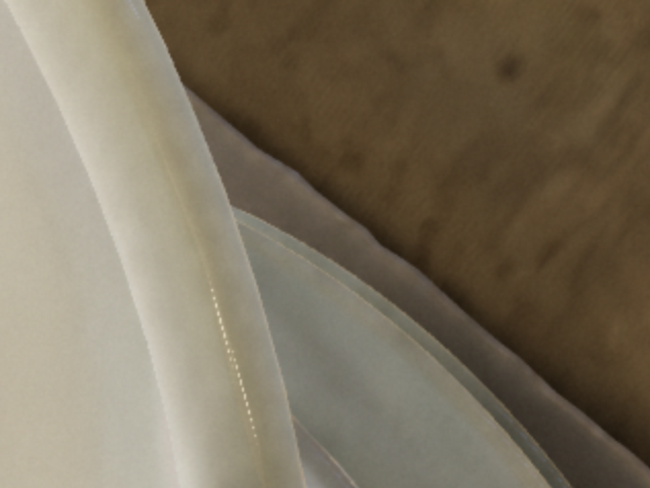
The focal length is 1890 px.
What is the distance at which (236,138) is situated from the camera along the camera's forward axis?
22.3 centimetres

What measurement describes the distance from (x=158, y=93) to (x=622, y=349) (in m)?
0.137

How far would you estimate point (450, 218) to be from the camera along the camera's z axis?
21.5 cm

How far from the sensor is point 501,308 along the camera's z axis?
214 millimetres

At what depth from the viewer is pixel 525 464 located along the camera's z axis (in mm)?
191

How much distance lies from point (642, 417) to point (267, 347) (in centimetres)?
13.6

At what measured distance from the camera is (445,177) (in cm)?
21.4

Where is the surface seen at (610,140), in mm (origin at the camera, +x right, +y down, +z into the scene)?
(30, -11, 202)

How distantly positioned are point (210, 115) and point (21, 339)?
0.332ft

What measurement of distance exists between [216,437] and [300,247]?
12.2 cm

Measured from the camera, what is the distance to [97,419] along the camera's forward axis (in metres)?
0.123

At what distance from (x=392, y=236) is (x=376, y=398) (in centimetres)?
2.5

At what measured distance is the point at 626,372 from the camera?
20.8 centimetres

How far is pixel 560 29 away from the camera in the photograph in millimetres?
202

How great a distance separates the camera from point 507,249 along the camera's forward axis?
21.2 cm

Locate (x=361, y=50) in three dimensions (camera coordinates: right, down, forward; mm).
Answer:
(4, -22, 215)

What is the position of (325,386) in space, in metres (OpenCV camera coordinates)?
(0.000, 0.016, 0.207)
